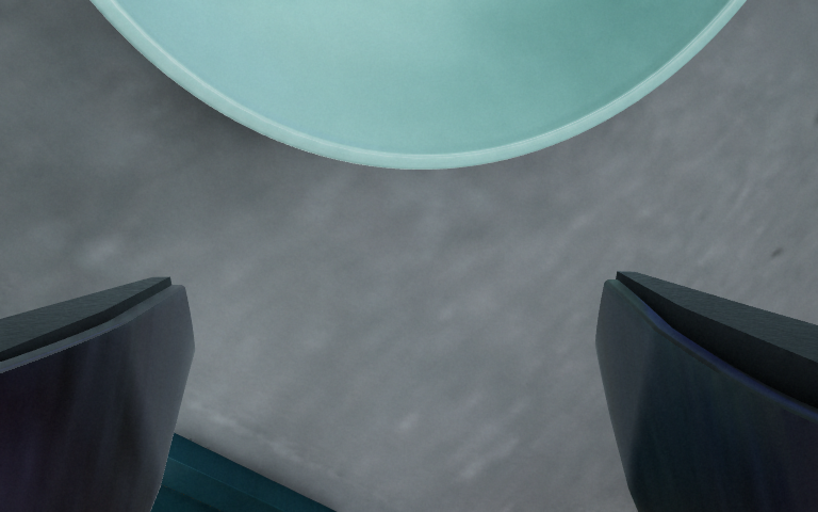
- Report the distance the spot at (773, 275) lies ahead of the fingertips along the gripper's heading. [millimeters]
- 133mm.
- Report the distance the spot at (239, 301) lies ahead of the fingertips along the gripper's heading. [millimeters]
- 100mm.
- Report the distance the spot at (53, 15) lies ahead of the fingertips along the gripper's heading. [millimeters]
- 93mm.
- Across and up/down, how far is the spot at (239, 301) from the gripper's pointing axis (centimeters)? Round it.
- 4cm to the left; 6cm down.
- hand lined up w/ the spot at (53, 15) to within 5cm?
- No.
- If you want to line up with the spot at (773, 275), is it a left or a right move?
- Right.
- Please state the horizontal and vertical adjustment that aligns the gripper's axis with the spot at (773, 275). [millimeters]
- 115mm to the right; 74mm down.
